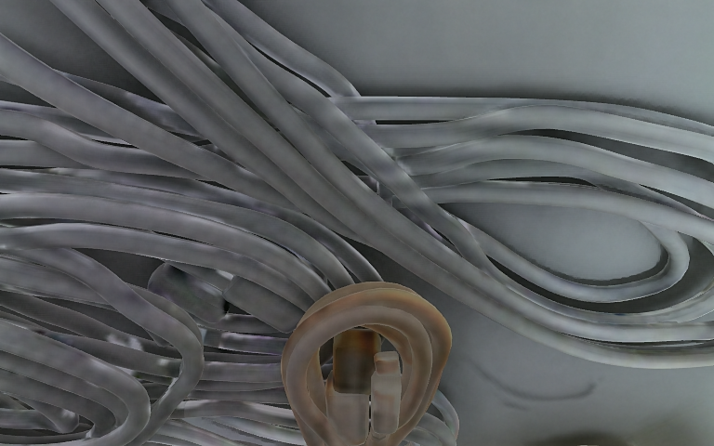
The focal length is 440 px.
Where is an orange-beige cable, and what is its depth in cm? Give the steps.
Location: (390, 421)
Edge pixels: (280, 363), (446, 363)
Apparent size = 446 - 280 = 166 px
True size ~ 2.8 cm
Distance from the camera = focal length * true size / apparent size = 440 * 2.8 / 166 = 7.4 cm
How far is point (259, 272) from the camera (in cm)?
7.3
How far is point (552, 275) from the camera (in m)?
0.09
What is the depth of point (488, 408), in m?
0.13
